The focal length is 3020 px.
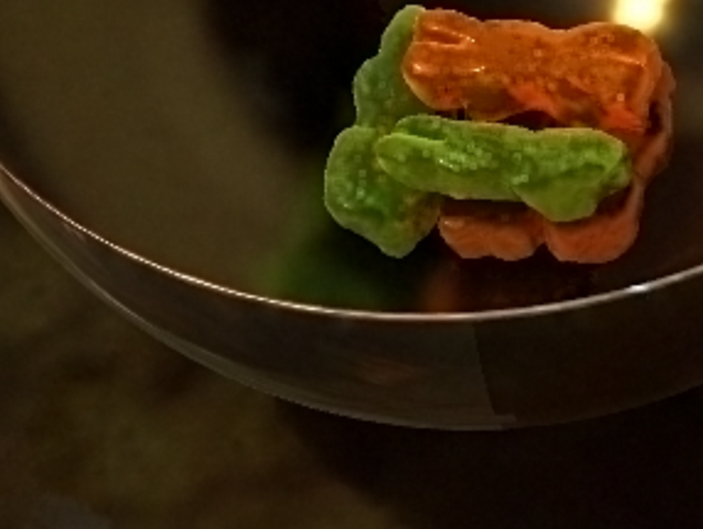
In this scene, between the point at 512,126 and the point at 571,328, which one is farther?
the point at 512,126

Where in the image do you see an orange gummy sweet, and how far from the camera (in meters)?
(455, 50), 0.341 meters

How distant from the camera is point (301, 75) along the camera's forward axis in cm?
35.9

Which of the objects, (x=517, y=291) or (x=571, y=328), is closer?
(x=571, y=328)

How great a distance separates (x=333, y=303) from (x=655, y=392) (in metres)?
0.06

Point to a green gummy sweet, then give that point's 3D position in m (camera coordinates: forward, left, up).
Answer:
(495,151), at (0.332, -0.016, 0.012)

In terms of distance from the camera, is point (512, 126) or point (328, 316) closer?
point (328, 316)

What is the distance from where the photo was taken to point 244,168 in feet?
1.15

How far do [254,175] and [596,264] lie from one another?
41mm

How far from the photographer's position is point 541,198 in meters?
0.33

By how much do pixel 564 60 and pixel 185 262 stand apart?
0.157 ft

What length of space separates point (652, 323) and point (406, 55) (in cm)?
7.6

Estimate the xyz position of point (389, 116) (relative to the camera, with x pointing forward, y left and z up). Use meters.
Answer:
(0.346, -0.004, 0.017)

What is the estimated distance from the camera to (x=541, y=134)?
0.33 meters

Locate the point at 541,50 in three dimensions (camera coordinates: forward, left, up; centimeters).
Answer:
(33.9, -2.1, 2.4)

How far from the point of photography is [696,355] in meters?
0.28

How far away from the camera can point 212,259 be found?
33.6 centimetres

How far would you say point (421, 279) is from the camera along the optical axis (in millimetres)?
345

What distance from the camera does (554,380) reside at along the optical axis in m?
0.28
